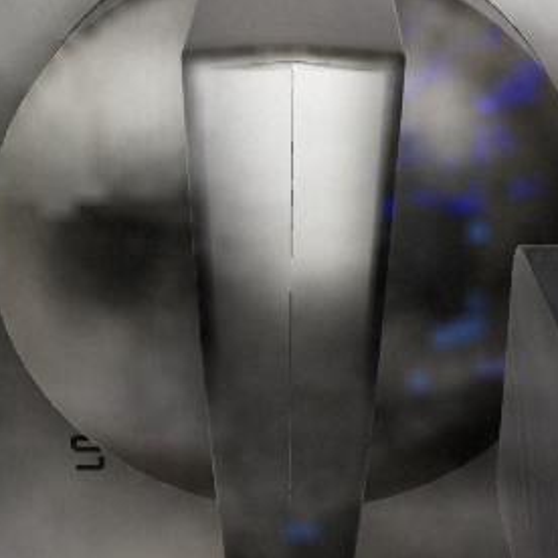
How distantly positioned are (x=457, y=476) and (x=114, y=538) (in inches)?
1.48

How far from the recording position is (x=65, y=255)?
9.1 cm

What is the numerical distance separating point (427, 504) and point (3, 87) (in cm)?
6.1

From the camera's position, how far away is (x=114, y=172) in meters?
0.09

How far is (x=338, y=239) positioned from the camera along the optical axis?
0.07 metres

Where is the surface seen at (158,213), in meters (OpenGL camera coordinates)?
(-0.009, 0.005, -0.087)

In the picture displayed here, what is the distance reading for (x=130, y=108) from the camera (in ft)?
0.28

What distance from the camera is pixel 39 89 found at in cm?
8.8

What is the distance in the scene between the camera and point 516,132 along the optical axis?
8.6 centimetres

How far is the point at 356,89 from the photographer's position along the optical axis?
2.58 inches

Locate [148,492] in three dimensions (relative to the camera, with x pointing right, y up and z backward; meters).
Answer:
(-0.014, -0.023, -0.123)

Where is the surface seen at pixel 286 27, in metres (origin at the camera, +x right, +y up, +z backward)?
(0.000, 0.015, -0.068)

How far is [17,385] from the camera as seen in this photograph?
117 millimetres

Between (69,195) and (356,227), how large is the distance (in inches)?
1.18

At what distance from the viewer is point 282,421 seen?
73 mm
